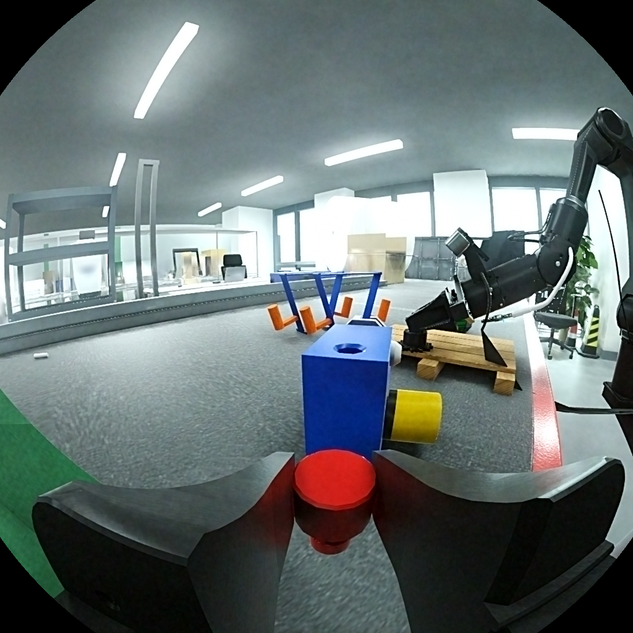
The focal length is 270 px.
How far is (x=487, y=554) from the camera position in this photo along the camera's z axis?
0.018 m

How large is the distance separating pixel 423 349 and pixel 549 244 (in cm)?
23.8

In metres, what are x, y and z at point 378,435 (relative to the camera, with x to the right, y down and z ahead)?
(0.041, 0.079, 0.161)

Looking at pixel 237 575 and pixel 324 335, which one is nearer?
pixel 237 575

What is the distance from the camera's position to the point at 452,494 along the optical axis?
0.100 ft

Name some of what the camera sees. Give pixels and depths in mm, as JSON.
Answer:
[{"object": "yellow cylinder", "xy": [420, 413], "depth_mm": 177}, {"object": "pallet", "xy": [442, 342], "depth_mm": 407}, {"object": "sprocket", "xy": [408, 342], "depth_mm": 380}, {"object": "red stepped cylinder", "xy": [336, 502], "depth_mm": 59}, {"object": "long grey beam", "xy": [42, 340], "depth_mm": 448}]

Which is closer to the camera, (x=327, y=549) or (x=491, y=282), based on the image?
(x=327, y=549)

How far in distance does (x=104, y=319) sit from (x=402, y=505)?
0.833 m

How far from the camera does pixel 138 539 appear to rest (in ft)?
0.039

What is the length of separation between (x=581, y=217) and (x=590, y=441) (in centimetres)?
171.7

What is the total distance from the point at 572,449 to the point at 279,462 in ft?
6.000

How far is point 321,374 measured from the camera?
0.164 m

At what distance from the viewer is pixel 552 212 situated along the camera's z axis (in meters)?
0.240

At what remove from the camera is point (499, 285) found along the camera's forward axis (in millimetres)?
287

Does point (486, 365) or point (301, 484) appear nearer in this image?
point (301, 484)

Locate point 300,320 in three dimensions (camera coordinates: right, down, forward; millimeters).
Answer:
(-36, 9, 585)

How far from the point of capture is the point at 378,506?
0.065 metres

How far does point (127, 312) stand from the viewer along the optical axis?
64.5 cm
